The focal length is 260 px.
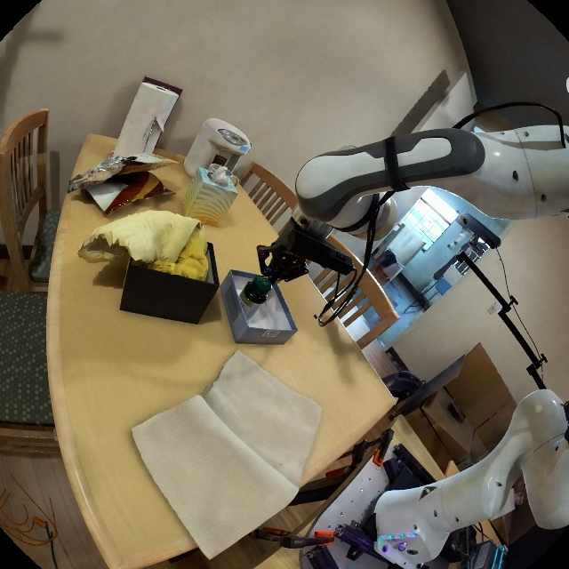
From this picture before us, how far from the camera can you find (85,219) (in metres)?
0.455

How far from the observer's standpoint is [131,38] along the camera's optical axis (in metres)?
0.535

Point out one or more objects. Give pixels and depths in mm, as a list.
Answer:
- black box [138,290]: 363 mm
- chair [388,315]: 843 mm
- beige-grey cloth [212,476]: 265 mm
- yellow cloth [184,255]: 433 mm
- open snack bag [112,189]: 510 mm

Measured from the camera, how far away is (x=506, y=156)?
17.3 cm

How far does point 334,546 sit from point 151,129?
1.147 m

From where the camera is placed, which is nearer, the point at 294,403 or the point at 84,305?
the point at 84,305

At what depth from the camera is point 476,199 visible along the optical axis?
219 millimetres

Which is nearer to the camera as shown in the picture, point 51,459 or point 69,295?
point 69,295

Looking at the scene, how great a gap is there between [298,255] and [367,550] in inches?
22.73

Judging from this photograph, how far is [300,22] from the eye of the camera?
0.764m

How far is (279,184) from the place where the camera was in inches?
48.87

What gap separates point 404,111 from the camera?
4.905 feet

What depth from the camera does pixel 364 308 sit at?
93.7 cm

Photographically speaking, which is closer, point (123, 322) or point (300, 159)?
point (123, 322)

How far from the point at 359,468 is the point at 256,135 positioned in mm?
1462

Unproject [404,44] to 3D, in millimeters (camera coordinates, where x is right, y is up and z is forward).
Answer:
(772, 1535, 1006)

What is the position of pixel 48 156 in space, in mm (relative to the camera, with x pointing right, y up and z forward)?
(-1036, 560, 689)

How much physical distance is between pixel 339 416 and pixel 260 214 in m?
0.815
